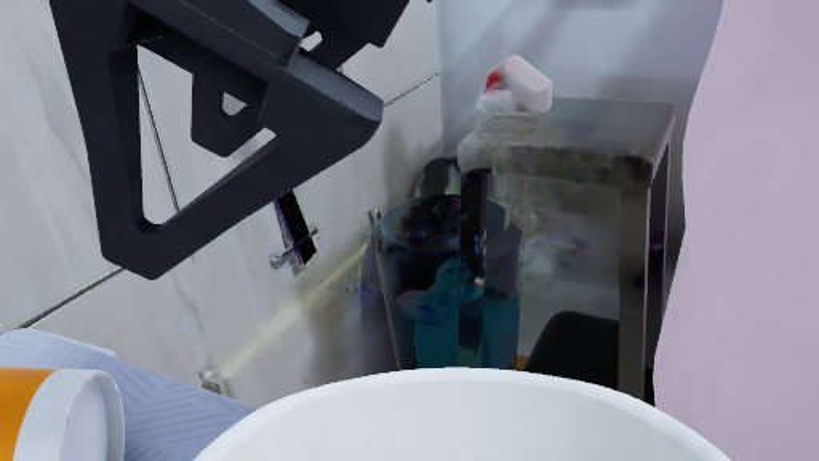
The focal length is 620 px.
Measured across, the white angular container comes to 0.084 m.
